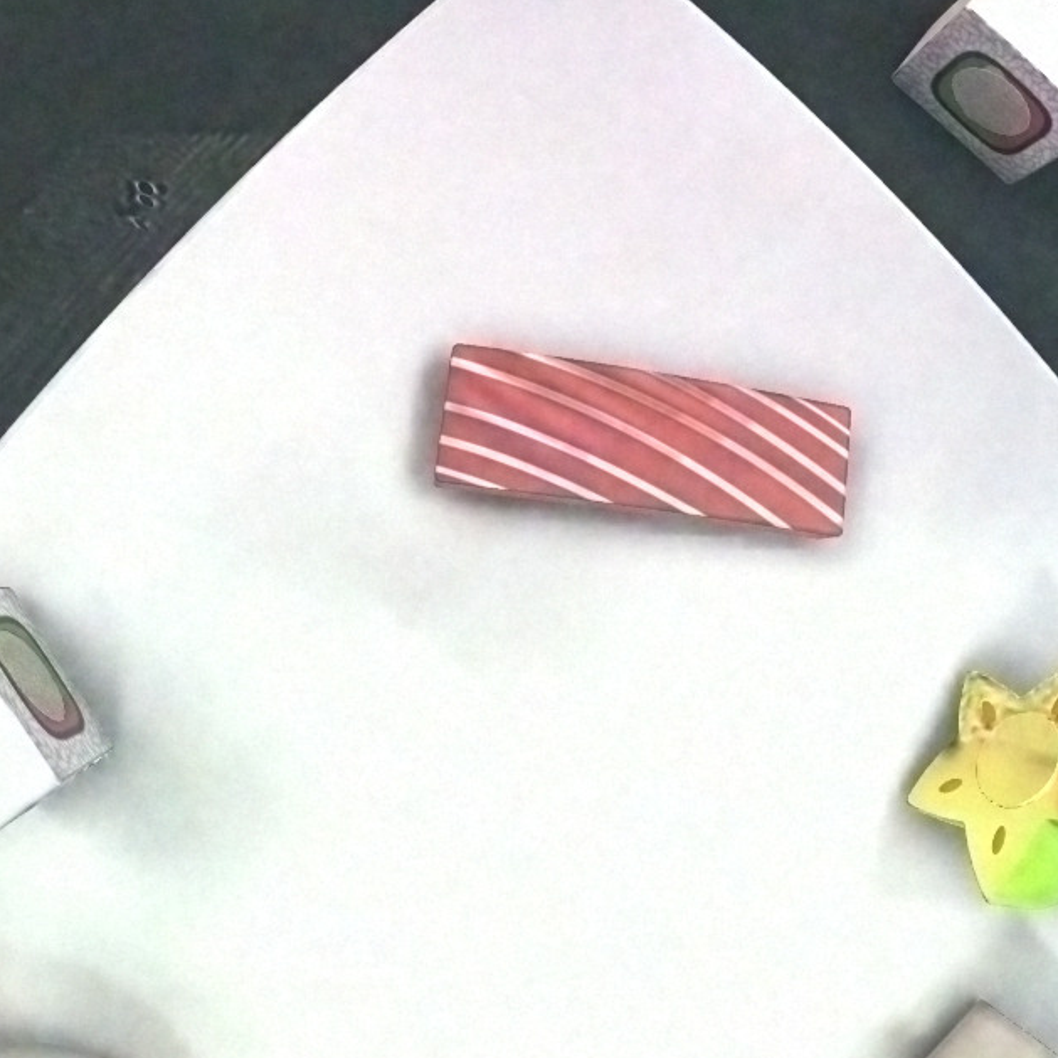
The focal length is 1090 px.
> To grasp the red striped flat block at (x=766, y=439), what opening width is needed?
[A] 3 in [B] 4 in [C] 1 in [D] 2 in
C
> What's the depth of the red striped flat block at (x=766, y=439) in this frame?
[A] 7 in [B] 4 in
A
